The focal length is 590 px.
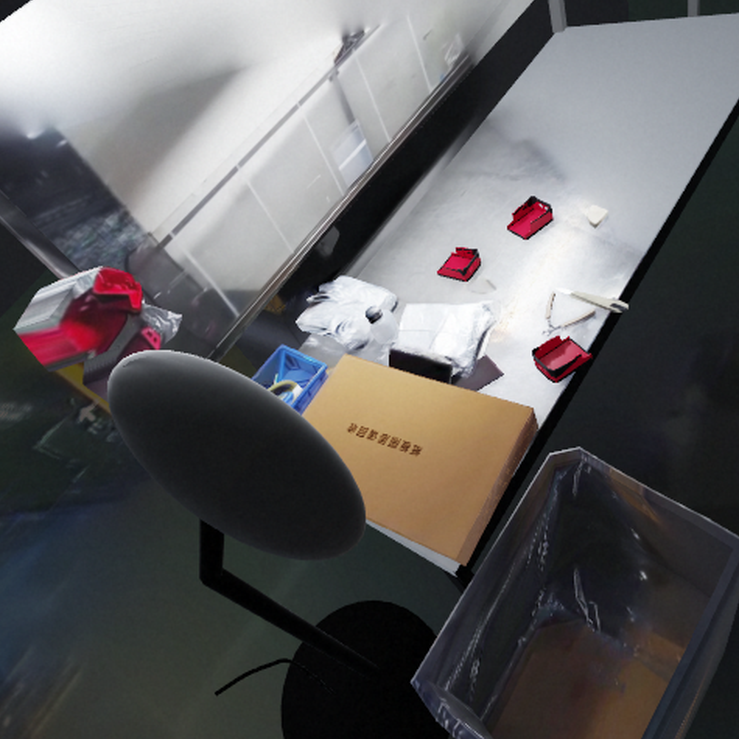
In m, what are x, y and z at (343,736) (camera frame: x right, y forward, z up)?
(-0.071, 1.570, -0.995)

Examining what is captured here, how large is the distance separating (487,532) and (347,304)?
27.24 inches

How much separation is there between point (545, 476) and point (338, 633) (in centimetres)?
97.8

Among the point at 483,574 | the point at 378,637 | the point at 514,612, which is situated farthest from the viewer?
the point at 378,637

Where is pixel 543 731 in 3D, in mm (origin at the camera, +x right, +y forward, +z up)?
(328, 1092, -682)

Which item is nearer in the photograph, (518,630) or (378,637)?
(518,630)

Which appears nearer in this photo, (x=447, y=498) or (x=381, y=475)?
(x=447, y=498)

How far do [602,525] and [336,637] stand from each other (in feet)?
2.985

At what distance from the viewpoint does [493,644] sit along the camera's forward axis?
1.159 m

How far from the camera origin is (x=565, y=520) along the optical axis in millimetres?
1232

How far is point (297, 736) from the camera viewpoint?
1613mm

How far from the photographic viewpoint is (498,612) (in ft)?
3.711

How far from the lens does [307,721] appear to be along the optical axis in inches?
64.13

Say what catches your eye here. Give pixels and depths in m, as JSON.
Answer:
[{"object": "transparent box", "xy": [616, 689], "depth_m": 1.087}]

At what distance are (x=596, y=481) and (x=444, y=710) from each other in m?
0.495

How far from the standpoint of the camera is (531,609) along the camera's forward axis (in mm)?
1223

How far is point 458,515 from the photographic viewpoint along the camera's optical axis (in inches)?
41.58

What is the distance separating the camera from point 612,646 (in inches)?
44.53
